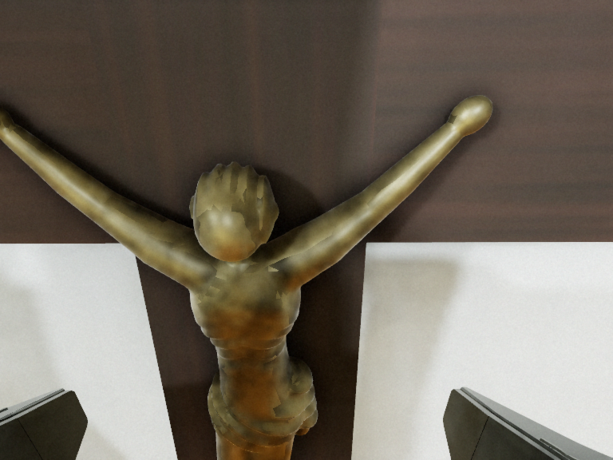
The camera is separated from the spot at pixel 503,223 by 3.0 inches.
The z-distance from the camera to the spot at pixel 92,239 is 3.1 inches.
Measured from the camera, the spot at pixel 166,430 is 6.5 inches away.
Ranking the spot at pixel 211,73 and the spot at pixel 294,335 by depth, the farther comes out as the spot at pixel 294,335.
